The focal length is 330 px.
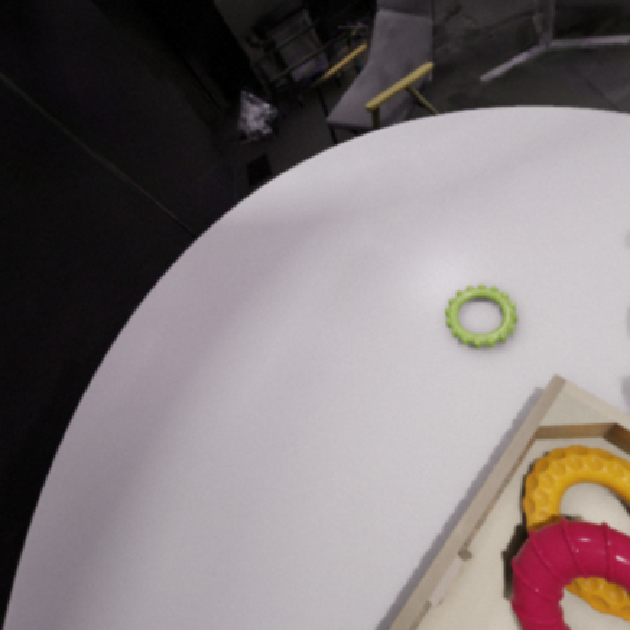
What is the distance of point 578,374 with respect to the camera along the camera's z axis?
0.861 feet

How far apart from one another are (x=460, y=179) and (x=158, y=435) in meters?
0.508

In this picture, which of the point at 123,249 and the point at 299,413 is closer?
the point at 299,413

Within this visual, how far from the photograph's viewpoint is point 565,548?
0.631 ft

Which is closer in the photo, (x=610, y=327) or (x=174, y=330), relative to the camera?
(x=610, y=327)

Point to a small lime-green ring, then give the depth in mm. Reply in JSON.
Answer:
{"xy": [454, 324], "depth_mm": 319}

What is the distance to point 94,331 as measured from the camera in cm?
118.9

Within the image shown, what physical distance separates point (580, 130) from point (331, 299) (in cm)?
38.4

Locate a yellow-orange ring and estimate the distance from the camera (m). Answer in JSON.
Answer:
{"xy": [600, 467], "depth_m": 0.218}

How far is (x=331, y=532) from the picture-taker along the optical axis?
0.312 meters

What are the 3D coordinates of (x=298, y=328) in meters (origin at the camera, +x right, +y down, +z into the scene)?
(-0.014, 0.007, 0.429)

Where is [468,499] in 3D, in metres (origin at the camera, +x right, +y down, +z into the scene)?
(0.124, 0.136, 0.271)

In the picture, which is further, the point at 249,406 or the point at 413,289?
the point at 249,406

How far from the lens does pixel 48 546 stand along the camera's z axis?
1.512 ft

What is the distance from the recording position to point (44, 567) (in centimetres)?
45.0

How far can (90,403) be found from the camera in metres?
0.553

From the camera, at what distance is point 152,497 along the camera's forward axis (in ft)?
1.380

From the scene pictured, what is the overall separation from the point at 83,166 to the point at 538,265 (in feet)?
5.557

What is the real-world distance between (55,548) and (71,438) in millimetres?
130
